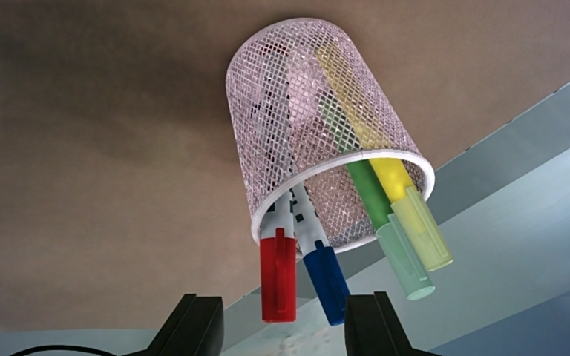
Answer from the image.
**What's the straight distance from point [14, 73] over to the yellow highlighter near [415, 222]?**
0.206 m.

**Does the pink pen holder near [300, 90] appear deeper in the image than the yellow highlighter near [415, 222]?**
Yes.

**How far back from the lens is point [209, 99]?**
0.250 m.

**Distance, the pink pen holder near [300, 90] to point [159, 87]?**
0.083 m.

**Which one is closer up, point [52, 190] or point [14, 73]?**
Point [14, 73].

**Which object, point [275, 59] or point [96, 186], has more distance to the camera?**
Point [96, 186].

